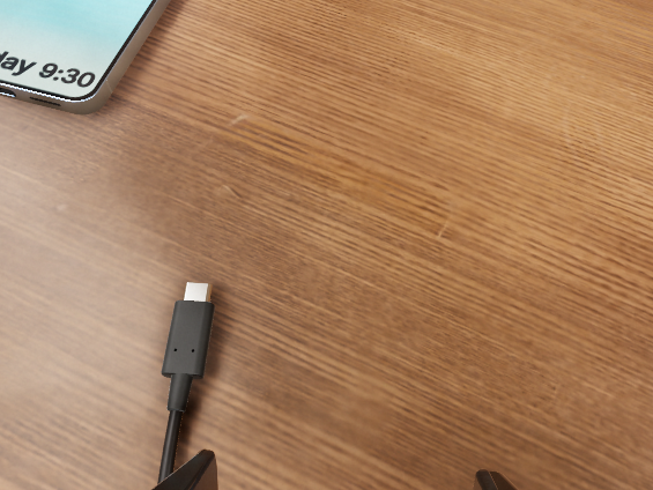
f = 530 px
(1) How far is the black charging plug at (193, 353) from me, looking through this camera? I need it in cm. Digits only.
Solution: 15.2
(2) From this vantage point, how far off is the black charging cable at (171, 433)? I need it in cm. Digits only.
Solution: 14.4
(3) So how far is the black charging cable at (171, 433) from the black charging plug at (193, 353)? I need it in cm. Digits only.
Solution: 2.2
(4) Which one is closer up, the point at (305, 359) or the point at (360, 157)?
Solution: point at (305, 359)
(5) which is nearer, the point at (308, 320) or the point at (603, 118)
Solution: point at (308, 320)
